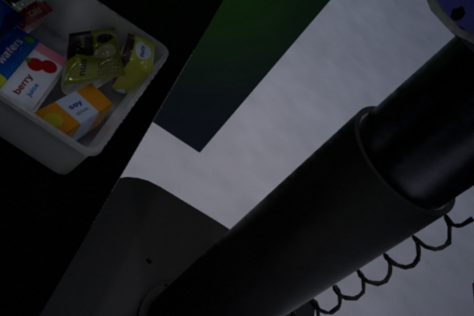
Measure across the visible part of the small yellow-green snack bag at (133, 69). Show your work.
Physical size: about 8.5 cm
Edges: (126, 92), (144, 38)
Size in pixels = sqrt((144 - 126)^2 + (92 - 38)^2) = 57 px
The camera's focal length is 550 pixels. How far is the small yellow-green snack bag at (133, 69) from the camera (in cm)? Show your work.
Distance = focal length * physical size / size in pixels = 550 * 8.5 / 57 = 82.0 cm
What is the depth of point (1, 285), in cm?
59.2
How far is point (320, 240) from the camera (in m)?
0.687
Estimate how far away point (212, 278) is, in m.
0.847
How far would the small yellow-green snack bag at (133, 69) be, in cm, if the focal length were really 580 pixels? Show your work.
Distance = focal length * physical size / size in pixels = 580 * 8.5 / 57 = 86.5 cm
